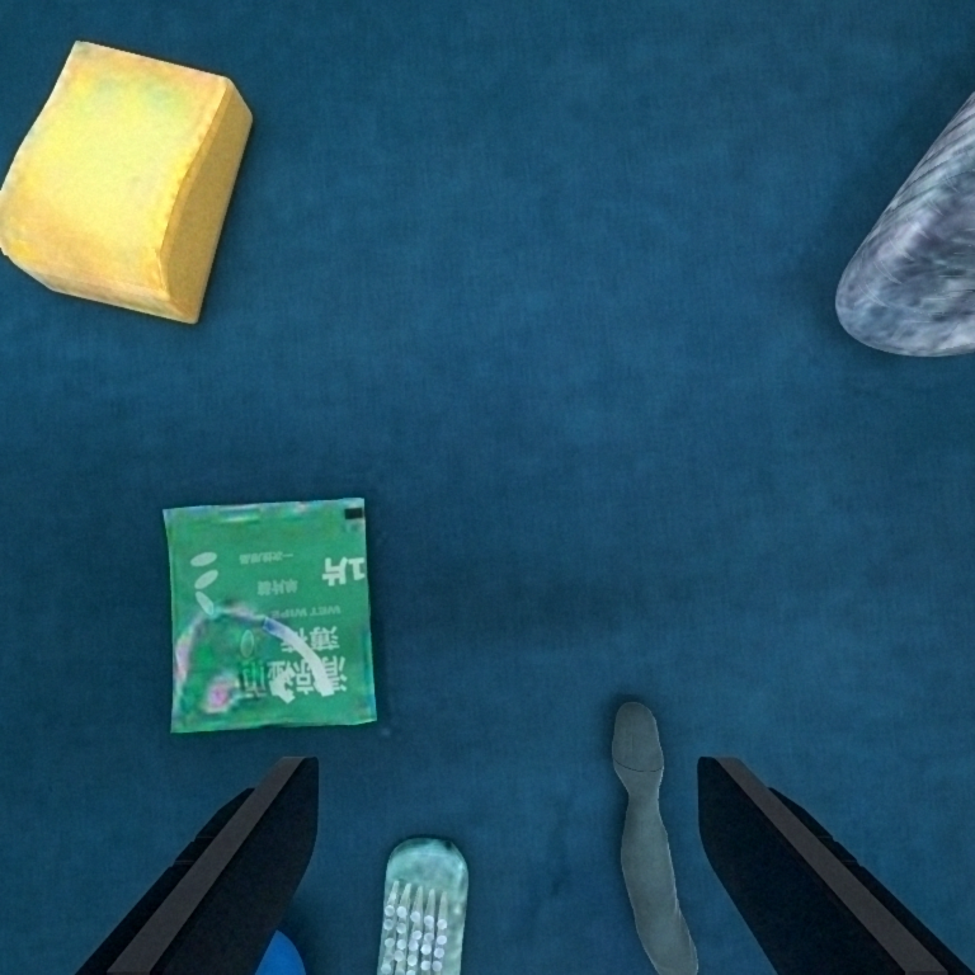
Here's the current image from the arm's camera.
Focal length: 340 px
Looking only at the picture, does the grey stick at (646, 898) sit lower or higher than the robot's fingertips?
Lower.
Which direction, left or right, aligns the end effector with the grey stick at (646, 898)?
Right.
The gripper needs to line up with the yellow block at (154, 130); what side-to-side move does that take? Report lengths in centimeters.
14.2 centimeters left.
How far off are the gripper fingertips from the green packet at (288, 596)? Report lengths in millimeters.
116 millimeters.
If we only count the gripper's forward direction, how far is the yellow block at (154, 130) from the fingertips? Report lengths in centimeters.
4.9 centimeters.
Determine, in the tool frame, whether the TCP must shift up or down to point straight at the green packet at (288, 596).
Up.
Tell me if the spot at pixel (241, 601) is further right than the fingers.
Nope.
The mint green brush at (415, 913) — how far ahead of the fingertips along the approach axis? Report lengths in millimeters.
59 millimeters.
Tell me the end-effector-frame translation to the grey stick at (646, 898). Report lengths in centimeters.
5.9 centimeters right, then 9.3 centimeters down, then 5.9 centimeters forward.
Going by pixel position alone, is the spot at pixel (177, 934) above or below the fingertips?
Below.
